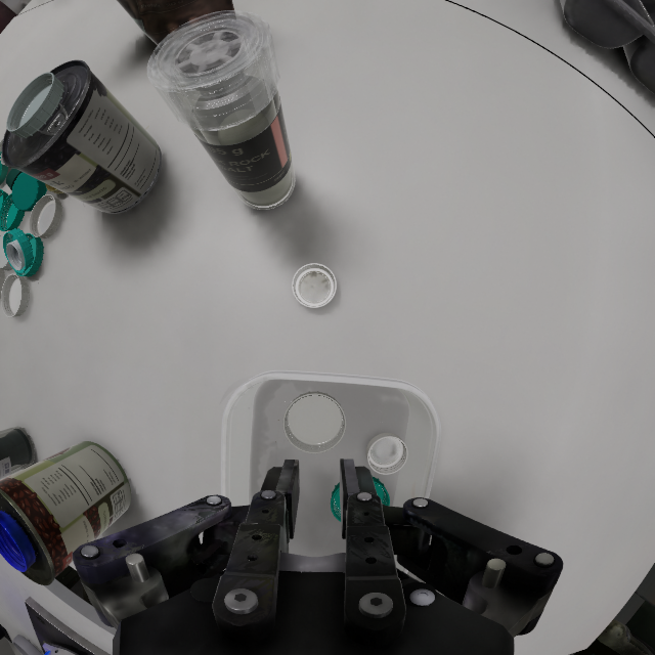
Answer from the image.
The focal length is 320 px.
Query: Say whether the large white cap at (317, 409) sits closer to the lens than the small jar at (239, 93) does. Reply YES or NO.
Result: NO
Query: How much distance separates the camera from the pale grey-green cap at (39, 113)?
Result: Around 9.2 centimetres
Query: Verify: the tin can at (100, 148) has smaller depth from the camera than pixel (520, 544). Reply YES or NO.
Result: NO
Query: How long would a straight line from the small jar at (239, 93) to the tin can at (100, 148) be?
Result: Around 11.8 centimetres
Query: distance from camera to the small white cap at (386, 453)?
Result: Around 20.7 centimetres
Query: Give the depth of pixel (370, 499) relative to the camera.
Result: Around 9.9 centimetres
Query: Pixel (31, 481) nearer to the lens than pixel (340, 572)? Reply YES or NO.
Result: NO
